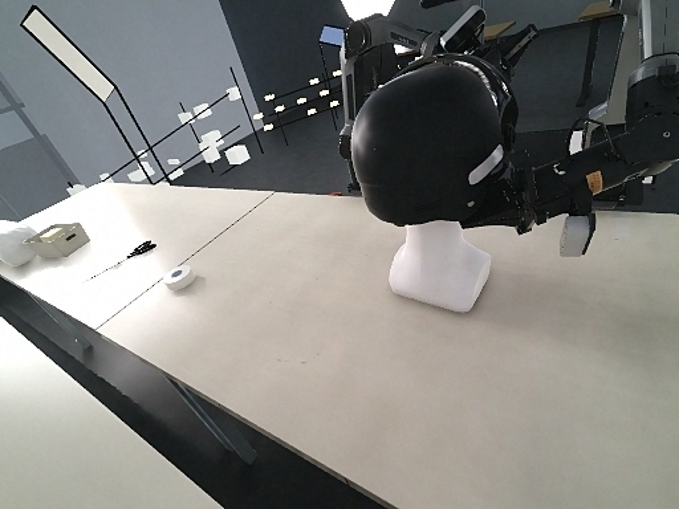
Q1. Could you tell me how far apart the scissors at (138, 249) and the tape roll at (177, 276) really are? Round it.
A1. Measured in 3D, the distance from the scissors at (138, 249) to the tape roll at (177, 276) is 30 cm.

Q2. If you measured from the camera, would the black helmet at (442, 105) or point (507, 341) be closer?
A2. Between the black helmet at (442, 105) and point (507, 341), the one that comes first in depth is the black helmet at (442, 105).

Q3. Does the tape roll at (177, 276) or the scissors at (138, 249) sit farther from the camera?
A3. Of the tape roll at (177, 276) and the scissors at (138, 249), the more remote from the camera is the scissors.

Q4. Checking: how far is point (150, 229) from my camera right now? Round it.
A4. Relative to the camera, point (150, 229) sits at a depth of 124 cm.

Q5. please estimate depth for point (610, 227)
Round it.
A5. The distance between the lens and point (610, 227) is 68 cm.

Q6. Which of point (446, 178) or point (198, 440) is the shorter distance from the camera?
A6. Of the two, point (446, 178) and point (198, 440), the one nearest the camera is point (446, 178).

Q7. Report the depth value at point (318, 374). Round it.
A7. Seen from the camera, point (318, 374) lies at a depth of 56 cm.

